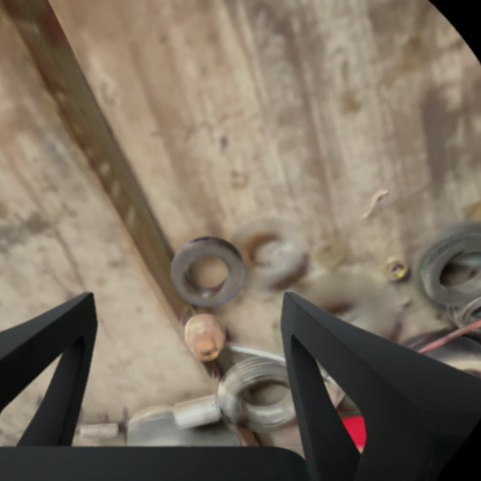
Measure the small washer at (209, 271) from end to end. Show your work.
Actual span ≈ 2.9 cm
Opposite edges: (171, 271), (245, 271)
Span in the image = 245 - 171 = 74 px
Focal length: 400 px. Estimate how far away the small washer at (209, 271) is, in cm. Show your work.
Depth = focal length · actual span / span in the image = 400 · 2.9 / 74 = 15.7 cm
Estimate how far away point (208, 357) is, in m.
0.166
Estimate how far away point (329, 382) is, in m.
0.185
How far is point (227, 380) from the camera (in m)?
0.186
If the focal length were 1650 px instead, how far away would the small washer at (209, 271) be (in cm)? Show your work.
Depth = focal length · actual span / span in the image = 1650 · 2.9 / 74 = 64.7 cm
